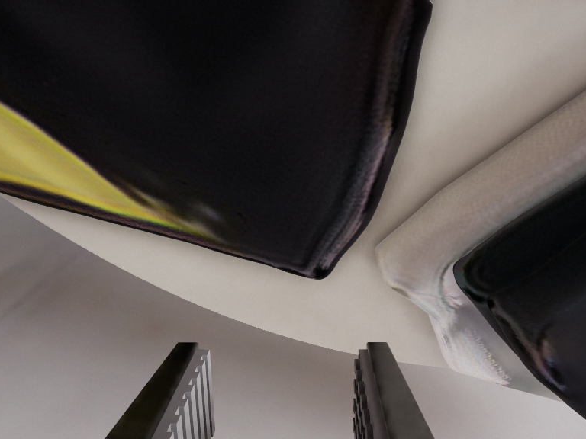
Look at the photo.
Tell me how far into the scene the surface at <188, 4> sits, measured from the camera. Reply in plain English.
Answer:
Roughly 144 millimeters from the viewpoint.
At what distance from the camera does the surface at <310, 70> appear? Reply in plain English.
Answer:
The surface at <310, 70> sits about 154 millimeters away.
If I'm looking through this camera, how far away is the surface at <37, 60>? Reply in plain English.
Answer:
The depth is 152 millimeters.
So how far is the surface at <37, 60> from the surface at <518, 348>? Reply in plain English.
Answer:
It's about 217 millimeters.
ok so the surface at <241, 238> and the surface at <518, 348>, which one is further away from the camera in this shot
Reply in plain English.
Answer:
The surface at <241, 238> is the farther one.
I'd like to know the distance between the surface at <176, 149> and the surface at <524, 173>. Reply in plain English.
Answer:
Roughly 145 millimeters in a straight line.
What depth would a depth sensor at the camera report for the surface at <176, 149>? Reply in plain English.
Answer:
About 165 millimeters from the camera.
